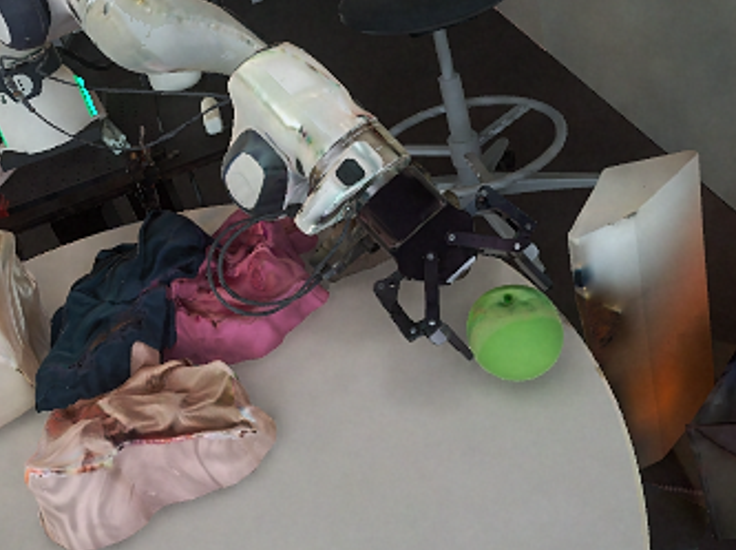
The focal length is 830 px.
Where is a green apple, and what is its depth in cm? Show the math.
Pixel: (509, 316)
Opposite edges: (466, 333), (563, 333)
Span in pixels = 563 - 466 = 97 px
Physical span ~ 7.8 cm
Distance = focal length * physical span / span in pixels = 830 * 7.8 / 97 = 66.7 cm
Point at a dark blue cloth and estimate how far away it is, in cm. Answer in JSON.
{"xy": [98, 343], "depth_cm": 85.5}
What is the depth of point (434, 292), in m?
0.728
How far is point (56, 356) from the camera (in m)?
0.878
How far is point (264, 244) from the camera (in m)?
0.926
